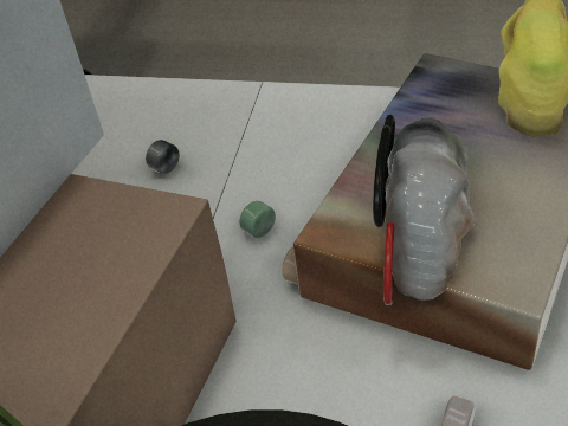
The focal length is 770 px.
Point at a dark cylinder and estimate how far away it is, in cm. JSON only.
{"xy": [162, 155], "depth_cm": 49.9}
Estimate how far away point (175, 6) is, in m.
2.205
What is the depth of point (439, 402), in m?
0.381
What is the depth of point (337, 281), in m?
0.406
